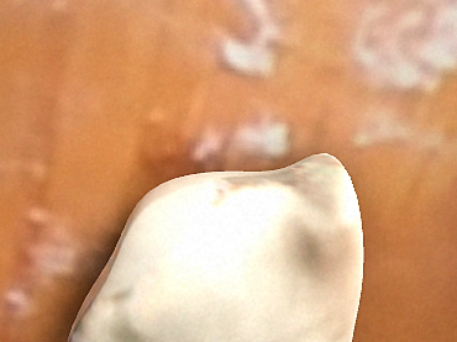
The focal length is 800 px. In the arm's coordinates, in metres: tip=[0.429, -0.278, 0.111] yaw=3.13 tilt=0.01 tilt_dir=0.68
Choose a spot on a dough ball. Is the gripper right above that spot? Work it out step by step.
Dough ball: at (252, 332)
Spot straight below the gripper: (158, 15)
Gap right in the picture ≈ 0.021 m
Gap up in the picture ≈ -0.055 m
Picture right, in the arm's axes = (cos(yaw), sin(yaw)) = (cos(3.13), sin(3.13)) = (-1.000, 0.012)
Picture up, in the arm's axes = (-sin(yaw), cos(yaw)) = (-0.012, -1.000)
Move = gap right * picture right + gap up * picture up = 0.021 * (-1.000, 0.012) + (-0.055) * (-0.012, -1.000) = (-0.020, 0.055) m
New position = tip + move = (0.429, -0.278) + (-0.020, 0.055) = (0.409, -0.223) m
Distance to move = sqrt((-0.020)^2 + 0.055^2) = 0.059 m
Lined up (within 0.02 m)? 0.059 >= 0.02, so no
